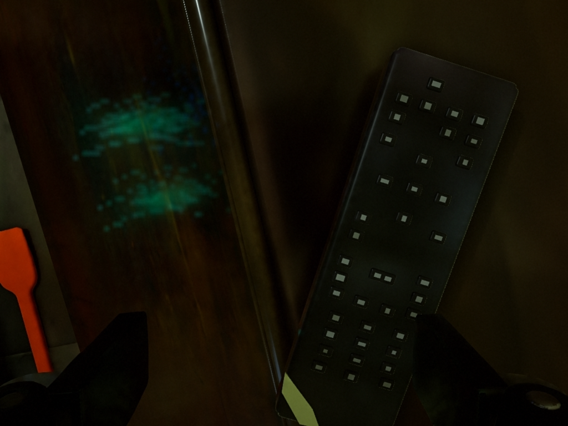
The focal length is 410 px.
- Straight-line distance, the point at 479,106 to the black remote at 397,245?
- Roughly 0.062 m
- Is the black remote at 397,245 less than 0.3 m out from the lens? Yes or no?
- Yes
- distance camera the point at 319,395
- Roughly 0.177 m
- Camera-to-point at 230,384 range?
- Roughly 0.239 m
